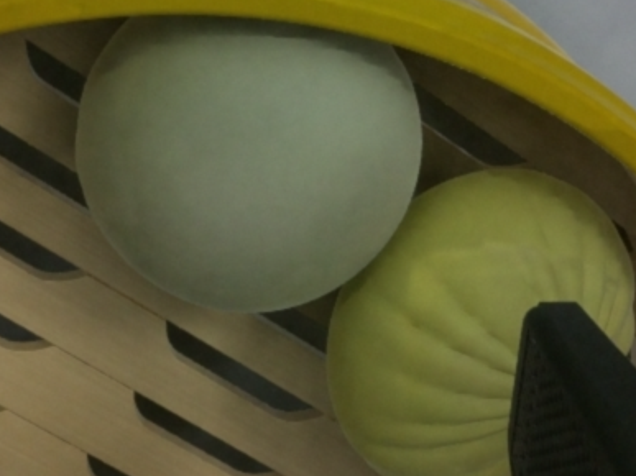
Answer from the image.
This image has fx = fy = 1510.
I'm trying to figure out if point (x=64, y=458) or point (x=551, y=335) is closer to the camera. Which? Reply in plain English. Checking point (x=64, y=458) against point (x=551, y=335), the one with less depth is point (x=551, y=335).
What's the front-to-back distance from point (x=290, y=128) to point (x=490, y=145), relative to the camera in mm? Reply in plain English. Behind point (x=290, y=128), at a greater camera distance, sits point (x=490, y=145), by 81 mm.
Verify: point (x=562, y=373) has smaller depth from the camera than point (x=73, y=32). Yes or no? yes
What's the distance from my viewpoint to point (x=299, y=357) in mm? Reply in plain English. Looking through the camera, point (x=299, y=357) is about 258 mm away.
